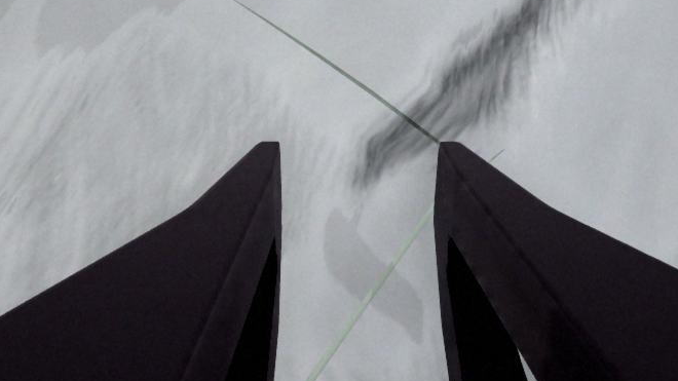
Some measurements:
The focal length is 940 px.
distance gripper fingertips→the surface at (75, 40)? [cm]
10.8

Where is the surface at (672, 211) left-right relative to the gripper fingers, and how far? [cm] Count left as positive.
-7.5

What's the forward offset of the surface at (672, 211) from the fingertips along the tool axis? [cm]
6.1

